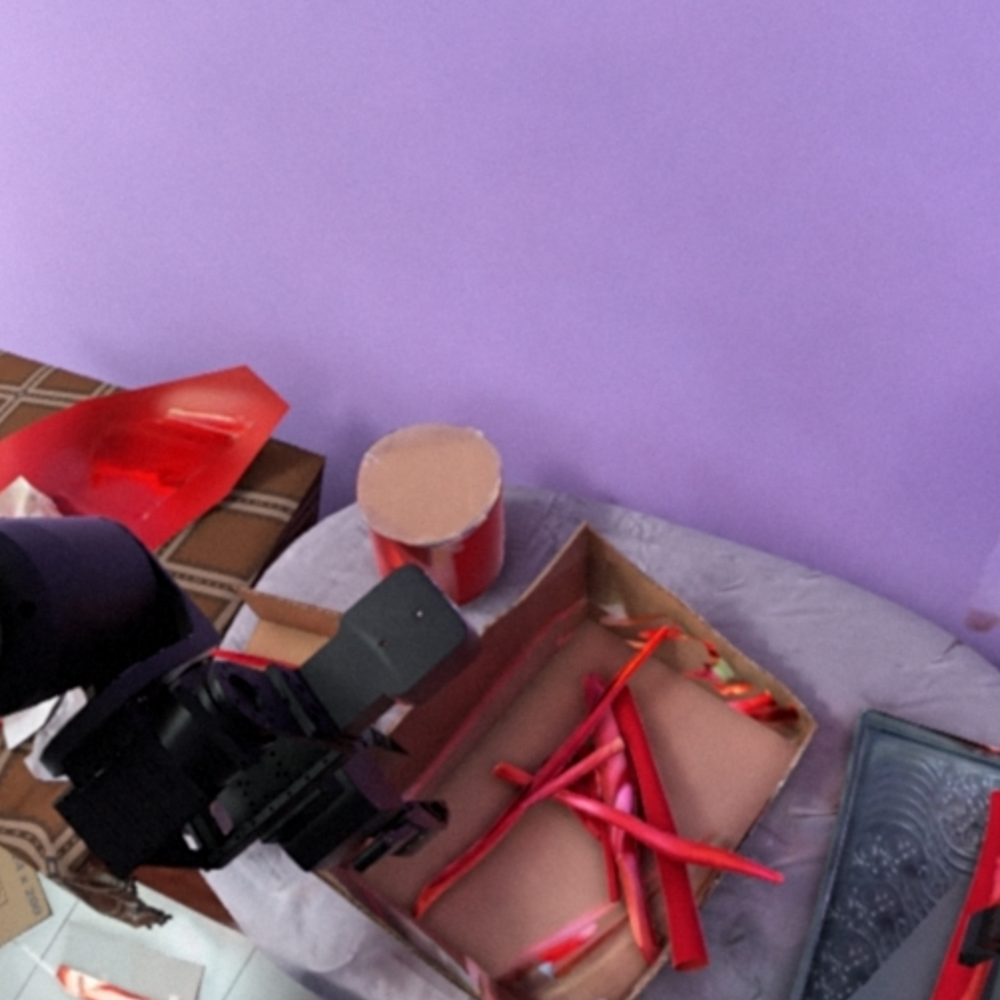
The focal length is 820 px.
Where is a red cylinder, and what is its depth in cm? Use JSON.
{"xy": [410, 503], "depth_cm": 71.6}
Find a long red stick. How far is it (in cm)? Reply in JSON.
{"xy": [450, 873], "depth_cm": 59.1}
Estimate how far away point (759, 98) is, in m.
0.473
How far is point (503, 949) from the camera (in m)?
0.563
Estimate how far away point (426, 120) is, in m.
0.607
